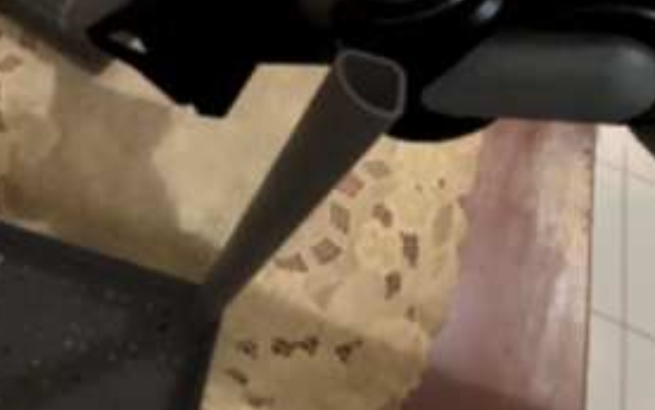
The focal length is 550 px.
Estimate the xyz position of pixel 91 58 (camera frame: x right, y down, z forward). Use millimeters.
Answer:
(-169, -104, 355)

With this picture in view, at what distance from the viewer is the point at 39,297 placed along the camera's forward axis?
0.28 meters

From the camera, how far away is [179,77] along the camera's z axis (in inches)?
10.47

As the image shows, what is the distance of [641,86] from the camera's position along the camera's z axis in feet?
0.57

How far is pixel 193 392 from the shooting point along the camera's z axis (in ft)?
0.94

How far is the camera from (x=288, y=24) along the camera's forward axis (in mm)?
231

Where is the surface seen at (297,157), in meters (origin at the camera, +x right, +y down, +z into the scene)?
(-0.008, -0.011, 0.128)

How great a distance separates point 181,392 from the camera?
0.950ft

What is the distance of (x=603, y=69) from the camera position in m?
0.17

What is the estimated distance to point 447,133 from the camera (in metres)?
0.21
